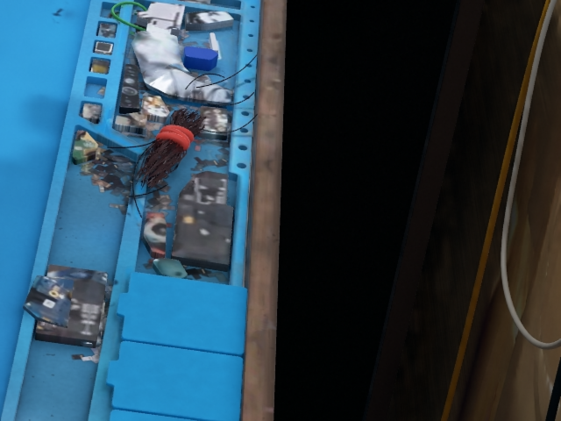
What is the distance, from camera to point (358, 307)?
143.8 cm

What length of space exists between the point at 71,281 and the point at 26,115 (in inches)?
5.47

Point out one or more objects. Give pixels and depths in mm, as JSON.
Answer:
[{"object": "blue circuit board", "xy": [45, 306], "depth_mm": 826}, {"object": "blue block", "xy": [198, 53], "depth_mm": 1016}, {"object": "dark board", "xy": [207, 232], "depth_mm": 891}, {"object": "silver angular block", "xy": [202, 23], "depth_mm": 1049}]

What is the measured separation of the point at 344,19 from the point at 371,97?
0.207 feet

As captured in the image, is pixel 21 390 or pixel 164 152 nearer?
pixel 21 390

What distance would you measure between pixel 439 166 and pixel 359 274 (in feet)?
0.353

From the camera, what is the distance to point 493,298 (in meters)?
1.497

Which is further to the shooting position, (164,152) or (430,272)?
(430,272)

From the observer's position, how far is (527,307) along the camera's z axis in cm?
137.6

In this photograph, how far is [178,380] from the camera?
794mm

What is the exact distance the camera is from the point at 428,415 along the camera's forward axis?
1.724 meters

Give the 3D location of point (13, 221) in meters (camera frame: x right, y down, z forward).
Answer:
(-0.120, 0.005, 0.883)

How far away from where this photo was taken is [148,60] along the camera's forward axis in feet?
3.299

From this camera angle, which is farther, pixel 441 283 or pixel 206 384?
pixel 441 283

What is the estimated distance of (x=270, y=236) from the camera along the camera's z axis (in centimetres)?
88.2

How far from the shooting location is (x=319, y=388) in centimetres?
148.2

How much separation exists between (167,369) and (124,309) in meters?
0.042

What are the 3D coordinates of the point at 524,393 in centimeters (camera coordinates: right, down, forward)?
(16.8, 12.6, 135.1)
